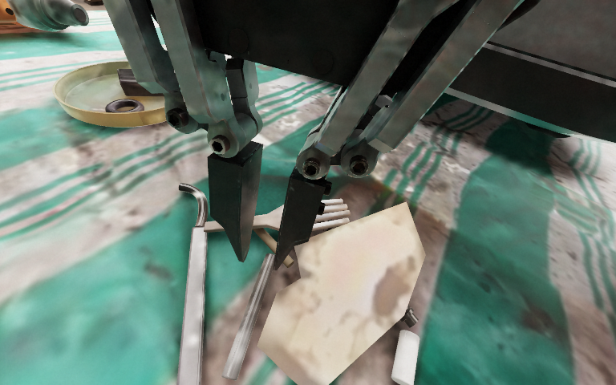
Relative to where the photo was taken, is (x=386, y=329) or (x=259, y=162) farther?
(x=386, y=329)

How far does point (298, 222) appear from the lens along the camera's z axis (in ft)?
0.263

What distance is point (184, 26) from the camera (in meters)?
0.045

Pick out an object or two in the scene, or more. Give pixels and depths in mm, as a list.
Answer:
- twig (271,241): 137 mm
- small white cylinder (407,376): 101 mm

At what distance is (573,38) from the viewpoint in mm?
182

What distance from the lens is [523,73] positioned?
205 millimetres

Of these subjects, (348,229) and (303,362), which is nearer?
(303,362)

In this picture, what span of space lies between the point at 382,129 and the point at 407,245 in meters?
0.104

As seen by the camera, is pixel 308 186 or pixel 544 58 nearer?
pixel 308 186

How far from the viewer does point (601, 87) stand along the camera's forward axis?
188 millimetres

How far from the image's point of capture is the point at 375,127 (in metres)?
0.054

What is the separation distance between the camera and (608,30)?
17.2cm

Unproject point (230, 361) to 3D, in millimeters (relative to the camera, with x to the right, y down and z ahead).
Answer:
(-33, 73, 96)

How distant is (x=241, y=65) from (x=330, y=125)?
0.041m

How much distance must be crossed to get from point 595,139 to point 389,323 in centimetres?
29.4

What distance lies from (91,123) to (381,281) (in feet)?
0.828

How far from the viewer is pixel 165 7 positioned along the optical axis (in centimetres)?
4.4

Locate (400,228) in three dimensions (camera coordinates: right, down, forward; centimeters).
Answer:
(5.8, 2.3, 13.8)
